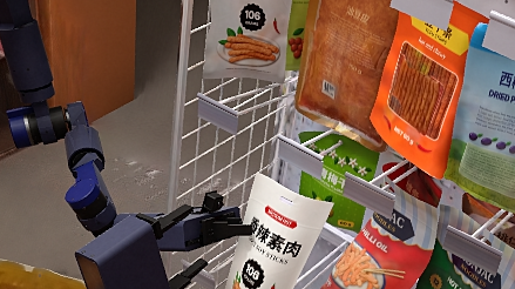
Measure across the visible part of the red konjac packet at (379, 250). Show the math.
Physical size ≈ 11.2 cm
Endpoints: (356, 237), (421, 274)
Apparent size = √((421 - 356)² + (274 - 237)²) = 75 px
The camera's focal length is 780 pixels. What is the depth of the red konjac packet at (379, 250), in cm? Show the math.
Distance from the camera = focal length · physical size / apparent size = 780 · 11.2 / 75 = 116.5 cm
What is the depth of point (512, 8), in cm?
117.8
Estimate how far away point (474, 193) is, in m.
1.026
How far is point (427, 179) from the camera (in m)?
1.186
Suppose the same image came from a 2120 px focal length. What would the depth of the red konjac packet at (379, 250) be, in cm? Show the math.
Distance from the camera = focal length · physical size / apparent size = 2120 · 11.2 / 75 = 316.6 cm
